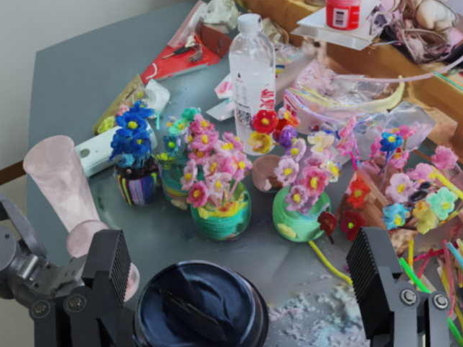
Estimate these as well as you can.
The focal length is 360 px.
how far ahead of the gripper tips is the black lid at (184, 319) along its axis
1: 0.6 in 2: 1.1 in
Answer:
2
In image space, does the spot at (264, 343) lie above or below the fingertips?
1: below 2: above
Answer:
1
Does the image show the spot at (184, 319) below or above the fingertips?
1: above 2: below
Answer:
2
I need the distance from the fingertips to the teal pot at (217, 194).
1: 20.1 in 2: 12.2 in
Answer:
2
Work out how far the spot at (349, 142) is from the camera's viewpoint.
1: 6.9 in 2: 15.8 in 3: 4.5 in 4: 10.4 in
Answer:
2
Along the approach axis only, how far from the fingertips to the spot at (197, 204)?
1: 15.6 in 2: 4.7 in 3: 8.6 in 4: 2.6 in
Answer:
3
